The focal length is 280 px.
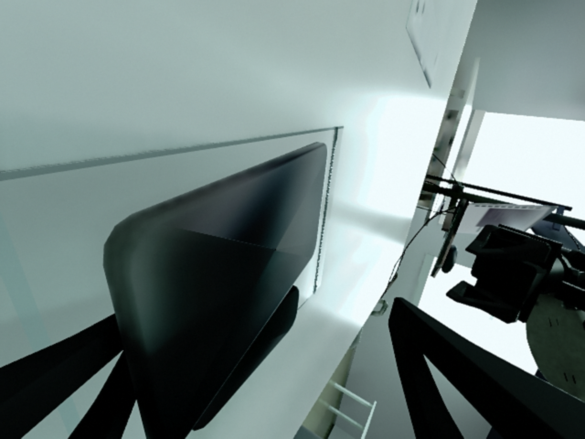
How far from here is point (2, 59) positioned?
0.066m

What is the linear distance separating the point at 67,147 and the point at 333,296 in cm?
35.3

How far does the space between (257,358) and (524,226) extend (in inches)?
50.57

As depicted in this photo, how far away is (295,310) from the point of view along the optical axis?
0.241 m

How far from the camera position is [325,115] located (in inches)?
8.53

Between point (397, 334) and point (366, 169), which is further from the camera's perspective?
point (366, 169)

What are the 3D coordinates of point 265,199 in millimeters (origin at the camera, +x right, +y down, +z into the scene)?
(-12, -9, 129)

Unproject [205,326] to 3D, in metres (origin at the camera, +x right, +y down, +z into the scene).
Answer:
(-0.033, 0.040, 0.105)

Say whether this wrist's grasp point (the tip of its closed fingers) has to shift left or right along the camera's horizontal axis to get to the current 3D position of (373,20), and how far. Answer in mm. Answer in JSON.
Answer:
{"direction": "right", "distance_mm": 76}

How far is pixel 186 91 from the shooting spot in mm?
110

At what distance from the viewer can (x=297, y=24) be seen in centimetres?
15.6

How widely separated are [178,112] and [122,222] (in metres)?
0.058

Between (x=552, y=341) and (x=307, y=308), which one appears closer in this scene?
(x=307, y=308)

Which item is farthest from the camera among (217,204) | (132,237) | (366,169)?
(366,169)

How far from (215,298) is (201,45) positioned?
0.323ft

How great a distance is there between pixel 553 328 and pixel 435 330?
1.478 feet

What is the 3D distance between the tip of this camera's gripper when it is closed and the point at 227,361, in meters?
0.045

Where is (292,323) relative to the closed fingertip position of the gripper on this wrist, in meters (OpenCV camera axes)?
(0.006, 0.055, 0.133)

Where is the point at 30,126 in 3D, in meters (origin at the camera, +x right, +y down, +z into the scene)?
(-0.069, -0.024, 0.074)

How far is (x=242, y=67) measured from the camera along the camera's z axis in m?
0.131

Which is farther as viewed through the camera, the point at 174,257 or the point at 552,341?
the point at 552,341

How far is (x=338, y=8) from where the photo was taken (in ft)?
0.619

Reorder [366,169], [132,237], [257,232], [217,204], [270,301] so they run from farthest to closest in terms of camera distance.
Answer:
[366,169]
[270,301]
[257,232]
[217,204]
[132,237]

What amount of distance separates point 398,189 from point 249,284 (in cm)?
54.5

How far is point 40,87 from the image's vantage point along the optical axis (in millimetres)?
74

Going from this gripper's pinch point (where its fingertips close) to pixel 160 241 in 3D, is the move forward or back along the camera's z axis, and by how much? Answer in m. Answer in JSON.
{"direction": "back", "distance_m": 0.034}

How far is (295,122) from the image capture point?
183mm
